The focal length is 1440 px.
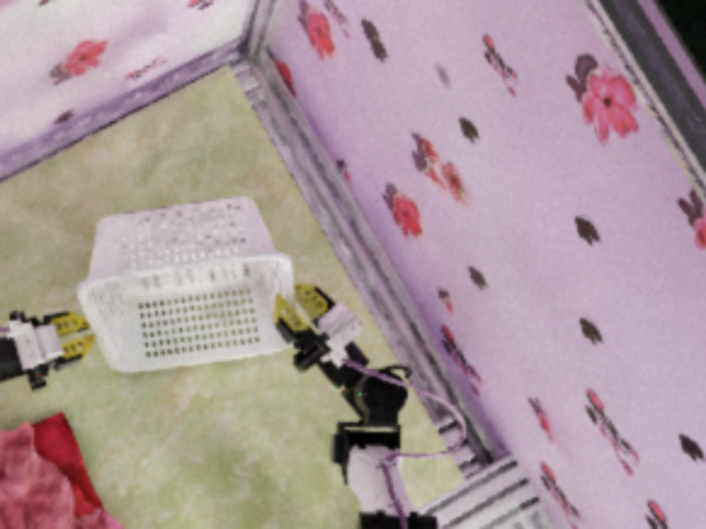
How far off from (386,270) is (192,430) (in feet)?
1.27

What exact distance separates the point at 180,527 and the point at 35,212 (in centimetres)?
49.8

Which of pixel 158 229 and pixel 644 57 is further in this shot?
pixel 158 229

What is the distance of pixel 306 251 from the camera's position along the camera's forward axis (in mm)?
2115

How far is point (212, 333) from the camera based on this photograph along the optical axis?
206.6 cm

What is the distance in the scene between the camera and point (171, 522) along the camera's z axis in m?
2.00

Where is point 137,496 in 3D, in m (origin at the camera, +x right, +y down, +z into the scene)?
(-0.303, 0.325, 2.003)

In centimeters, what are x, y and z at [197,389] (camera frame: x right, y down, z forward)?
(-22.2, 17.9, 204.7)

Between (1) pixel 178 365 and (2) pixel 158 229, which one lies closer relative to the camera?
(2) pixel 158 229

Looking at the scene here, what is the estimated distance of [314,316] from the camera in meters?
1.87

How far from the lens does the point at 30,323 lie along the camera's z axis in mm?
1758

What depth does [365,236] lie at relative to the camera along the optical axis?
2.19 meters

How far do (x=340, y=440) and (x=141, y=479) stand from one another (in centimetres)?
33.7

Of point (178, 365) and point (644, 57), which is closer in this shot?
point (644, 57)

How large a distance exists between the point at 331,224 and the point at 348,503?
425 millimetres

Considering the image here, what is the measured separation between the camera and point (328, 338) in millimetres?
1782

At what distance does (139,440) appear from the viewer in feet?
6.62
